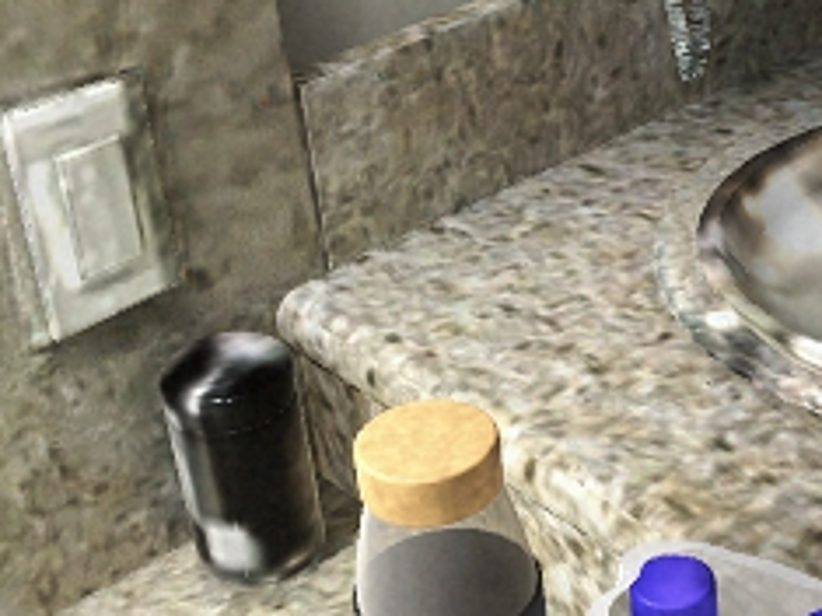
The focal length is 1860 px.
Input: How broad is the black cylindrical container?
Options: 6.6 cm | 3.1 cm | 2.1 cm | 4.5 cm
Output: 6.6 cm
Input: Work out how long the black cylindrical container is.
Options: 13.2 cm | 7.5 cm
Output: 13.2 cm
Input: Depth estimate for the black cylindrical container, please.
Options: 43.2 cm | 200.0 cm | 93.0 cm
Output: 93.0 cm
